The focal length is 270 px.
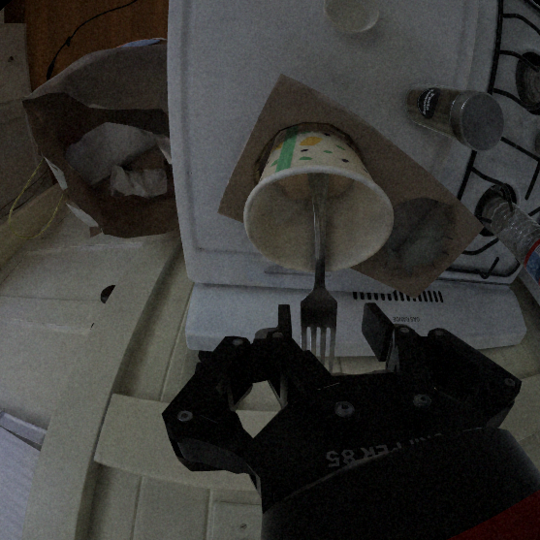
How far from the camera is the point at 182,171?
0.249 metres

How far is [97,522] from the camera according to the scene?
0.158 m

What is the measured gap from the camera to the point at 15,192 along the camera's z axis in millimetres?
861

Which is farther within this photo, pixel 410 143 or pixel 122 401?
pixel 122 401

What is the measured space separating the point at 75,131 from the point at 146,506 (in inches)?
24.73

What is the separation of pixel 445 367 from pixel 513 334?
41.5 centimetres

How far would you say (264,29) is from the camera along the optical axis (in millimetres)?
161

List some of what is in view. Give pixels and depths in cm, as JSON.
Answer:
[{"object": "spice jar", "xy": [426, 111], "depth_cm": 16.1}, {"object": "silver fork", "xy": [319, 304], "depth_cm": 18.9}, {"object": "small translucent lid", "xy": [349, 1], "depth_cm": 13.7}, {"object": "stove grate", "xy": [492, 80], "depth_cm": 18.2}]

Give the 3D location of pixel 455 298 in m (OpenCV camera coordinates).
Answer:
(0.303, 0.042, 0.361)

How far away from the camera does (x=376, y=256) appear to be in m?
0.219

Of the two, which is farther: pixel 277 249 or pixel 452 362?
pixel 277 249

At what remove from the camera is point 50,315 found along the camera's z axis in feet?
1.815

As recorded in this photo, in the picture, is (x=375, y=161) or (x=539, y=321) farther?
(x=539, y=321)

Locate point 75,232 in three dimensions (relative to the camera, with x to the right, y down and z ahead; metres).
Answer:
(-0.842, -0.176, 0.933)

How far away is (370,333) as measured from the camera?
0.149m

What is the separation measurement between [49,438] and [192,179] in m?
0.375

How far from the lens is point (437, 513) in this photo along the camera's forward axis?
0.021 meters

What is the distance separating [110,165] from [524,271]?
88.1cm
